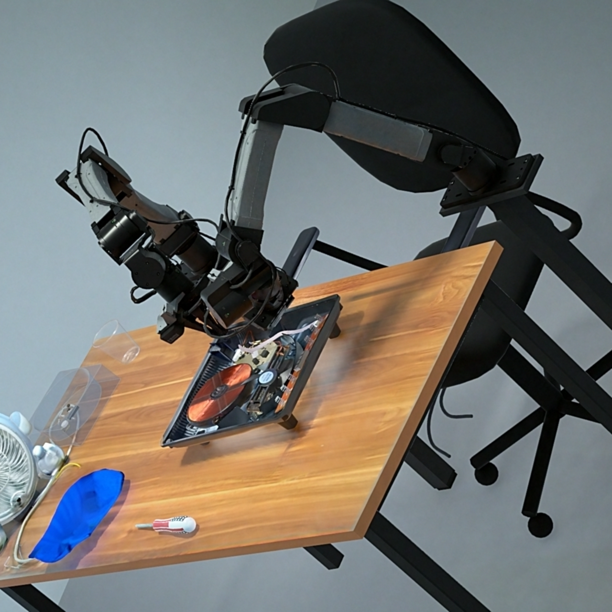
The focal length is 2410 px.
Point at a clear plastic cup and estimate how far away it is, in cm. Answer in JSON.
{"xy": [120, 343], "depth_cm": 469.1}
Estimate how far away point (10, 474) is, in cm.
455.6
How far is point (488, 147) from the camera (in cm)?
458.4
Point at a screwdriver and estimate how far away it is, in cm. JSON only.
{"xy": [183, 527], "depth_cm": 406.0}
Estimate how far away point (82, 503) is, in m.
4.34
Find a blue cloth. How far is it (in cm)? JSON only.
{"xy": [81, 521], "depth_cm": 432.6}
